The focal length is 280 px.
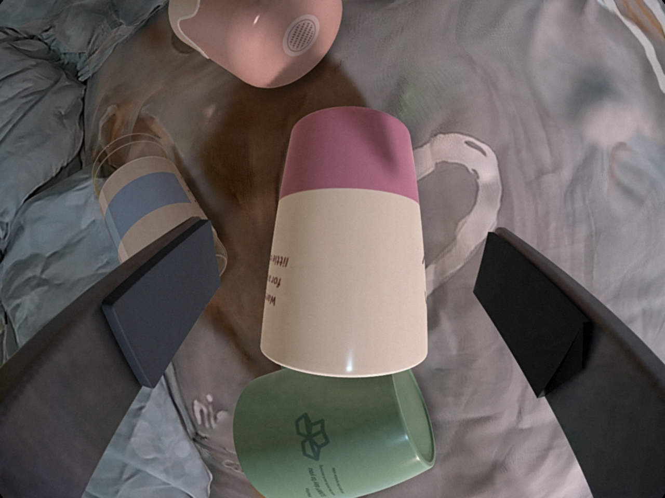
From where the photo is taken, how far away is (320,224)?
10.4 cm

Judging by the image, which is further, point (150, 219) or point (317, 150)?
point (150, 219)

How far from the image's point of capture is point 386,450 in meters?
0.10

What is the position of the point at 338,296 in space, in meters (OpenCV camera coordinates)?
(0.002, 0.017, 0.098)

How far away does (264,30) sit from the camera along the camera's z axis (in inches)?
4.26

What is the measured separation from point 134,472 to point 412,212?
1.158ft

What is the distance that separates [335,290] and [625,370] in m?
0.09

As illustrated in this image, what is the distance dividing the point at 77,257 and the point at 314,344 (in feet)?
1.01

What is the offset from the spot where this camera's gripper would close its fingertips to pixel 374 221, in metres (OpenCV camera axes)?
(0.011, -0.013, 0.025)

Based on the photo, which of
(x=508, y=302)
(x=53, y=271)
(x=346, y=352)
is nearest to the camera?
(x=508, y=302)

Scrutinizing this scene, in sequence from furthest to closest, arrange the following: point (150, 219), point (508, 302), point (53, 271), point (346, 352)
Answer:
point (53, 271) > point (150, 219) > point (346, 352) > point (508, 302)

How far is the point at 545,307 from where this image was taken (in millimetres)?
45

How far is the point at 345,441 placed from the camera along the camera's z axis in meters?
0.10

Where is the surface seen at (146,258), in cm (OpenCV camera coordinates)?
(-3.9, 0.2, 5.0)

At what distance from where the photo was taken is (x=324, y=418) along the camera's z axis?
0.11m

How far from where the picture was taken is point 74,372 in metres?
0.03

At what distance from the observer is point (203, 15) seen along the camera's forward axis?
4.23 inches

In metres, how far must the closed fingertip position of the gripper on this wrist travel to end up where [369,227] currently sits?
0.03

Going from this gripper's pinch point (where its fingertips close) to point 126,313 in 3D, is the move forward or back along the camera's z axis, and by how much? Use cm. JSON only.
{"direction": "back", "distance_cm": 3.9}

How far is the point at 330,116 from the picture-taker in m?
0.11

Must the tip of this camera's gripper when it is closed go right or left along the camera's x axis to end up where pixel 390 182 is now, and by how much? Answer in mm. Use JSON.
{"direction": "right", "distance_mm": 18}

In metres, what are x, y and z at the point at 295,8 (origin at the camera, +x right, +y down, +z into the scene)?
(-0.019, -0.123, 0.108)

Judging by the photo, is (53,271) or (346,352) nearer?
(346,352)

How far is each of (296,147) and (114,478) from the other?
360 mm

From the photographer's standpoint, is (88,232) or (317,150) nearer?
(317,150)

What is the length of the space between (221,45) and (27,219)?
12.27 inches
